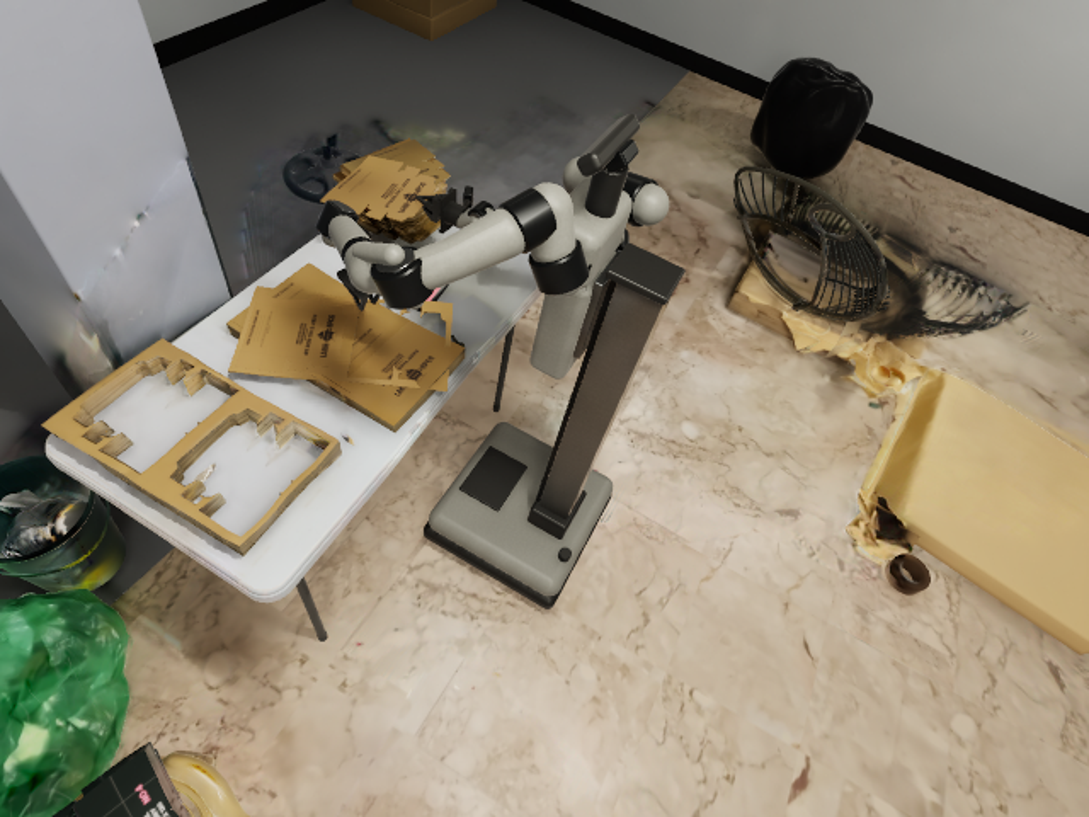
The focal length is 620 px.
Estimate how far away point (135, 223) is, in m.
1.234
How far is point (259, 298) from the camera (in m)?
1.535
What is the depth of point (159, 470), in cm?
121.1
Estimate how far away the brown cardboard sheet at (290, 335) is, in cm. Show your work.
True size ~ 22.0 cm
Opposite edges: (248, 328), (341, 344)
Size in pixels = sqrt((341 - 248)**2 + (344 - 328)**2) = 94 px
Distance from the camera = focal length * true size / size in pixels = 620 * 22.0 / 94 = 145.1 cm
